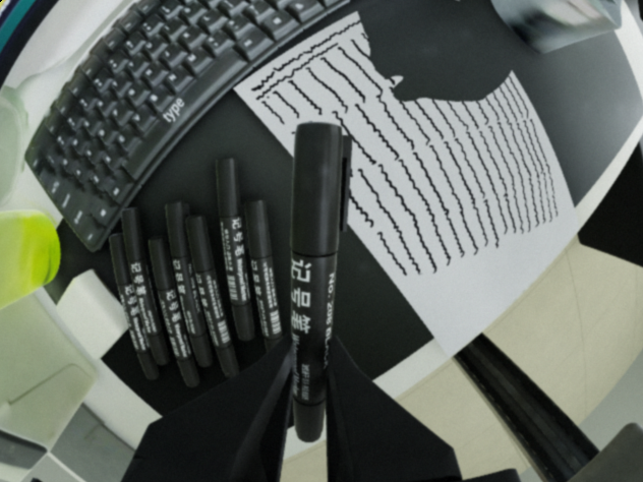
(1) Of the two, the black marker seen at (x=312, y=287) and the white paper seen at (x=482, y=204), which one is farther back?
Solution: white paper
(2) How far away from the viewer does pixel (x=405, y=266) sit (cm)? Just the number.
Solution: 21.8
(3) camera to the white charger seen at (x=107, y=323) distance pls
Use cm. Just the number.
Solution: 18.2
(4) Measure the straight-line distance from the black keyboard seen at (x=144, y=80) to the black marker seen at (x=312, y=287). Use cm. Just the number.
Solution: 19.6
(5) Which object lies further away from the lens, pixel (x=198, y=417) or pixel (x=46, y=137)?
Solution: pixel (x=46, y=137)
